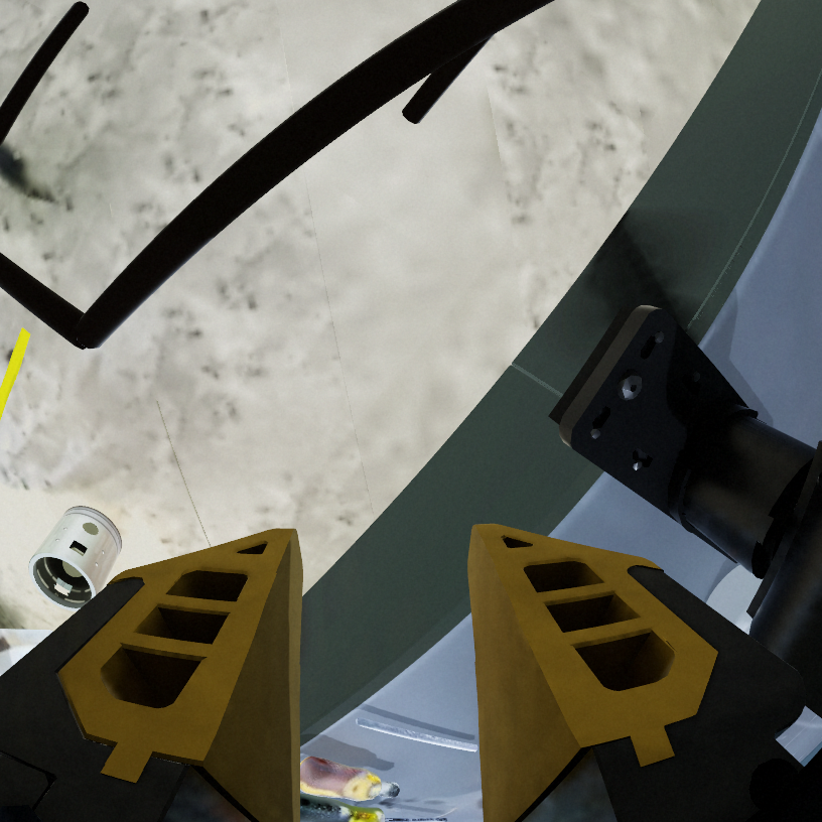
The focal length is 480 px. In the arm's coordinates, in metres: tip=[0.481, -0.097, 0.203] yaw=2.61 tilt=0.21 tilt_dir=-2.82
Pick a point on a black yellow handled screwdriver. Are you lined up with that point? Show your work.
Black yellow handled screwdriver: at (314, 816)
Going straight down, the gripper lands at: (328, 319)
Gap right in the image ≈ -0.046 m
Gap up in the image ≈ -0.344 m
Image right, in the arm's axes = (cos(yaw), sin(yaw)) = (cos(2.61), sin(2.61)) = (-0.862, 0.507)
Image up, in the arm's axes = (-sin(yaw), cos(yaw)) = (-0.507, -0.862)
Move = gap right * image right + gap up * image up = -0.046 * (-0.862, 0.507) + (-0.344) * (-0.507, -0.862) = (0.214, 0.273) m
New position = tip + move = (0.481, -0.097) + (0.214, 0.273) = (0.695, 0.176) m
Distance to move = sqrt(0.214^2 + 0.273^2) = 0.347 m
Lined up (within 0.02 m)? 0.347 >= 0.02, so no
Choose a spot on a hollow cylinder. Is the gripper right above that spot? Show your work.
Hollow cylinder: at (83, 561)
Going straight down, the gripper lands at: (328, 319)
Gap right in the image ≈ -0.196 m
Gap up in the image ≈ -0.157 m
Image right, in the arm's axes = (cos(yaw), sin(yaw)) = (cos(2.61), sin(2.61)) = (-0.862, 0.507)
Image up, in the arm's axes = (-sin(yaw), cos(yaw)) = (-0.507, -0.862)
Move = gap right * image right + gap up * image up = -0.196 * (-0.862, 0.507) + (-0.157) * (-0.507, -0.862) = (0.249, 0.036) m
New position = tip + move = (0.481, -0.097) + (0.249, 0.036) = (0.730, -0.061) m
Distance to move = sqrt(0.249^2 + 0.036^2) = 0.252 m
Lined up (within 0.02 m)? 0.252 >= 0.02, so no
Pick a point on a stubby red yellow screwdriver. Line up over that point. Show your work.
Stubby red yellow screwdriver: at (346, 786)
Going straight down, the gripper lands at: (328, 319)
Gap right in the image ≈ -0.018 m (measured parallel to the ground, though from here the point appears right of the landing spot)
Gap up in the image ≈ -0.287 m
Image right, in the arm's axes = (cos(yaw), sin(yaw)) = (cos(2.61), sin(2.61)) = (-0.862, 0.507)
Image up, in the arm's axes = (-sin(yaw), cos(yaw)) = (-0.507, -0.862)
Move = gap right * image right + gap up * image up = -0.018 * (-0.862, 0.507) + (-0.287) * (-0.507, -0.862) = (0.161, 0.238) m
New position = tip + move = (0.481, -0.097) + (0.161, 0.238) = (0.642, 0.141) m
Distance to move = sqrt(0.161^2 + 0.238^2) = 0.287 m
Lined up already (within 0.02 m)? 0.287 >= 0.02, so no
